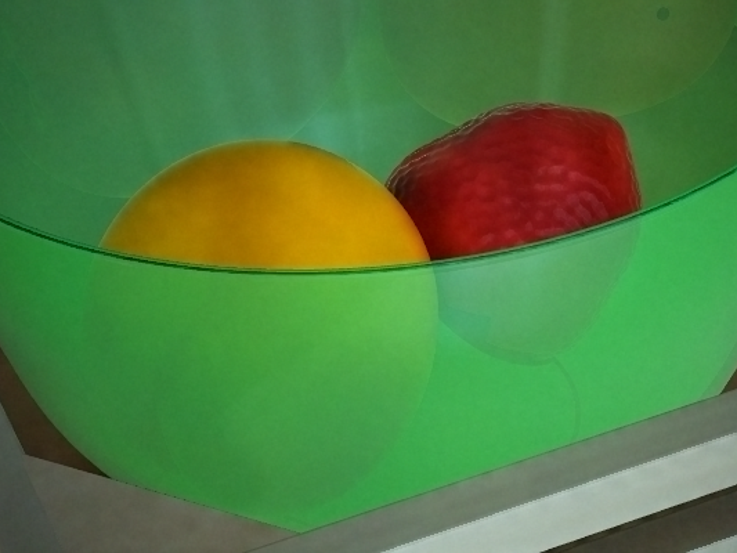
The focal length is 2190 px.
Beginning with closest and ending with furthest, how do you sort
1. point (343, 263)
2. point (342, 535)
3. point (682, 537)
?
point (342, 535) < point (682, 537) < point (343, 263)

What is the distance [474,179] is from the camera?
37.0 cm

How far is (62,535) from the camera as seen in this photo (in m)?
0.30

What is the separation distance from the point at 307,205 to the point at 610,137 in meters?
0.07

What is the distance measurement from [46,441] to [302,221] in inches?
3.20

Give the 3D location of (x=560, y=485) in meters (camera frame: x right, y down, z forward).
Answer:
(0.026, 0.028, 0.297)

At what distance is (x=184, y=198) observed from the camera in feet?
1.12

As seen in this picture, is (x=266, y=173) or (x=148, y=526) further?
(x=266, y=173)

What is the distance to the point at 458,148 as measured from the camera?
376 millimetres

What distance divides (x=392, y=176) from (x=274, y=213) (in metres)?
0.05

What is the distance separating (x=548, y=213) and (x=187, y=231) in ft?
0.22

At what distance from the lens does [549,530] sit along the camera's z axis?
299mm

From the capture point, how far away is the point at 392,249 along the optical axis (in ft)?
1.13

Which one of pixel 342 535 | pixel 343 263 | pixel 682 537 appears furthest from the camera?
pixel 343 263

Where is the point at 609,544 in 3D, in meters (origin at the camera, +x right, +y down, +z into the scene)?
(0.035, 0.039, 0.315)

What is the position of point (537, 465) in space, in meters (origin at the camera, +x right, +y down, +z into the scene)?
(0.023, 0.026, 0.301)

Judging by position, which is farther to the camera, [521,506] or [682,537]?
[682,537]

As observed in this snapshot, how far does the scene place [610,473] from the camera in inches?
11.75

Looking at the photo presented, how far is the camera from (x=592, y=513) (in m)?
0.30

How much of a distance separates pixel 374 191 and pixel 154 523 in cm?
7.8

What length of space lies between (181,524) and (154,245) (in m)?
0.06

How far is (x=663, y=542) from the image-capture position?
0.31m

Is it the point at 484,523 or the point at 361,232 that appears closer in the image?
the point at 484,523
